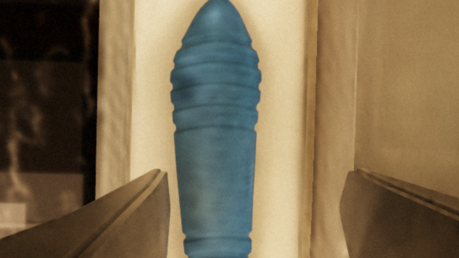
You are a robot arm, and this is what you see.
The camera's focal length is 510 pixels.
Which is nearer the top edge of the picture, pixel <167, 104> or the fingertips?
Pixel <167, 104>

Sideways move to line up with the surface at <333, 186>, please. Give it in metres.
0.025 meters to the right

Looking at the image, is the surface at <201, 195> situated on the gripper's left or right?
Left

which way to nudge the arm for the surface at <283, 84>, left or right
Right

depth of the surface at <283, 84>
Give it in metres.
Approx. 0.142 meters

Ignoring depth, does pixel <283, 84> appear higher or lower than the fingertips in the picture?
Higher

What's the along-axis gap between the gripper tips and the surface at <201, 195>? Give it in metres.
Approx. 0.017 meters

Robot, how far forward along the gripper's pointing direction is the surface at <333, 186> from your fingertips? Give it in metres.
Approx. 0.027 meters

